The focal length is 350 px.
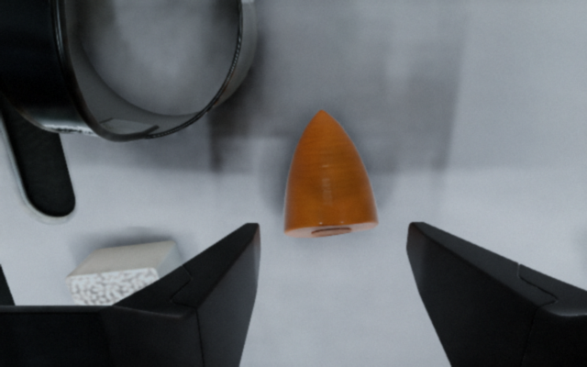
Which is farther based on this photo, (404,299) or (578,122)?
(404,299)

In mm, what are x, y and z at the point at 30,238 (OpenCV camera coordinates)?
(-115, 24, 155)

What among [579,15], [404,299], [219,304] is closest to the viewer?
[219,304]

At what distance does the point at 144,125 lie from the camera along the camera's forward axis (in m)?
0.108

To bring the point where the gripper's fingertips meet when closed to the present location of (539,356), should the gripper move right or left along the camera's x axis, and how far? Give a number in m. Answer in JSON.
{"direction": "right", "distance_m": 0.027}

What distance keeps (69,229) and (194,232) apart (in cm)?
5.5

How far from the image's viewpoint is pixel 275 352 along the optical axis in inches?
6.84

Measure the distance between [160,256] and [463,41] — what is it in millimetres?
136

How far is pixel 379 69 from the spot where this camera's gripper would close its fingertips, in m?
0.062

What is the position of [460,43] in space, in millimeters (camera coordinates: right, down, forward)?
(57, -48, 121)

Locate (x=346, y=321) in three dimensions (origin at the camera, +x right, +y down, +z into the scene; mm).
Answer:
(25, 65, 165)

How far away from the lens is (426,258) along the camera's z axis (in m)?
0.093

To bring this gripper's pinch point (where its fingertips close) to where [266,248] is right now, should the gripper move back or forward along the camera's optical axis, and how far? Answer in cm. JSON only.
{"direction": "forward", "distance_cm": 4.3}

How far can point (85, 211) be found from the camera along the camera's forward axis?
0.149 m

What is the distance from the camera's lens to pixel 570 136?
0.131m

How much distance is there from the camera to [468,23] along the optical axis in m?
0.118

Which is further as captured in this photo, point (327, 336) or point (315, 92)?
point (327, 336)

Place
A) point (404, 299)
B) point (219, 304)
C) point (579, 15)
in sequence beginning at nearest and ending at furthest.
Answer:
1. point (219, 304)
2. point (579, 15)
3. point (404, 299)

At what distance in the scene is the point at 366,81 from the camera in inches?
4.97

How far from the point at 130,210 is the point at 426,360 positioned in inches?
6.08

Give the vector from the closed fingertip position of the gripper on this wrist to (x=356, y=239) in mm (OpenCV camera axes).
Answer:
(14, 7, 40)

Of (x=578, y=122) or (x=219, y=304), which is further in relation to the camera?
(x=578, y=122)

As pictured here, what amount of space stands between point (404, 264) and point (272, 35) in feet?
0.351

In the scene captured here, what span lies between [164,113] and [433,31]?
0.100 m

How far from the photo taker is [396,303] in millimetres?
161

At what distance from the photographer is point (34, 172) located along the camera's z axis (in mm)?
150

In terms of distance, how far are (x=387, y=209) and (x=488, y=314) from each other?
77 mm
